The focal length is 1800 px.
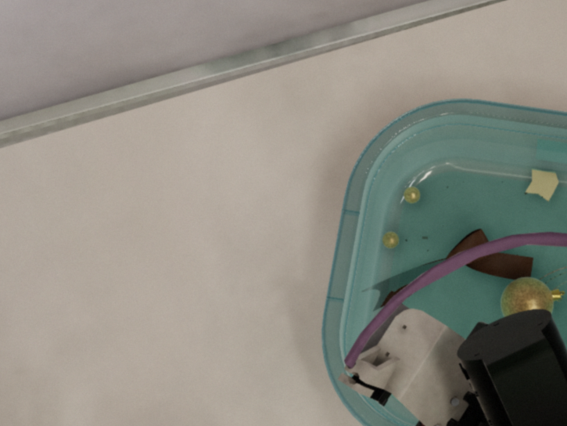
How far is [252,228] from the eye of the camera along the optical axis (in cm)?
137.9

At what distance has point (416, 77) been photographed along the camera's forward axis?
139.0 centimetres

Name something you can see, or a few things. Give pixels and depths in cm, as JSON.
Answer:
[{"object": "flat cream fragment", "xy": [550, 179], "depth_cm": 135.4}]

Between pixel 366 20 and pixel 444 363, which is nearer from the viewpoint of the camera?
pixel 444 363

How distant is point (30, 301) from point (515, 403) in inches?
20.43

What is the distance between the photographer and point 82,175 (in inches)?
55.28

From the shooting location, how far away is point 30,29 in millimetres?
1281

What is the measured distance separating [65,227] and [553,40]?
404 millimetres

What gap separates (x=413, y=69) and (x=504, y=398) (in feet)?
1.522

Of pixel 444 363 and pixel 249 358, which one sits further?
pixel 249 358

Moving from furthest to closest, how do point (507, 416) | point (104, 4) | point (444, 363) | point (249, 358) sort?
point (249, 358) > point (104, 4) > point (444, 363) > point (507, 416)

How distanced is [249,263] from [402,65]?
0.637 ft

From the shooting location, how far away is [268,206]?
1.381m

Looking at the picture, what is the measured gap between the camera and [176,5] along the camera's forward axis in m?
1.307

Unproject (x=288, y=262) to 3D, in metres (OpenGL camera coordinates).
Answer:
(0.004, -0.038, -1.369)

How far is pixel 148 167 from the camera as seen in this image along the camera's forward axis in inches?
55.08

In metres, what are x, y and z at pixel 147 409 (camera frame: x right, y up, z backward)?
(-0.103, -0.148, -1.357)

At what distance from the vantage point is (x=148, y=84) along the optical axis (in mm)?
1440
